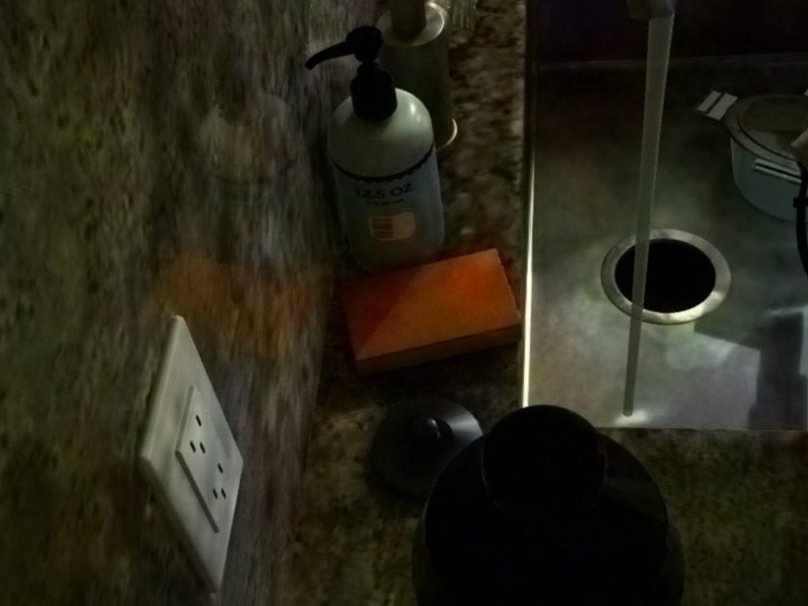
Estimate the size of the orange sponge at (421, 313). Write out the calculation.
Real size ~ 10.9 cm
Endpoints: (348, 330), (512, 293)
Size in pixels = sqrt((512 - 348)**2 + (330 - 293)**2) = 168 px
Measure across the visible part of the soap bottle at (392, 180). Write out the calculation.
Real size ~ 6.6 cm
Endpoints: (337, 191), (438, 171)
Size in pixels = sqrt((438 - 337)**2 + (191 - 171)**2) = 103 px
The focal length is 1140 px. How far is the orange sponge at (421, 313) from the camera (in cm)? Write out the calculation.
Depth = focal length * real size / size in pixels = 1140 * 10.9 / 168 = 74.0 cm
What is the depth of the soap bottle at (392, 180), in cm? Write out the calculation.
Depth = focal length * real size / size in pixels = 1140 * 6.6 / 103 = 73.0 cm
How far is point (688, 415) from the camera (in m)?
0.866
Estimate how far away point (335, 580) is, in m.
0.655
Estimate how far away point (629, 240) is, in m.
0.978
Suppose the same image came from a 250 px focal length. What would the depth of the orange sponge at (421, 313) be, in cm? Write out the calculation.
Depth = focal length * real size / size in pixels = 250 * 10.9 / 168 = 16.2 cm
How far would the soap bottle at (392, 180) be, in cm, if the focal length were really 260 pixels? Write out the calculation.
Depth = focal length * real size / size in pixels = 260 * 6.6 / 103 = 16.7 cm
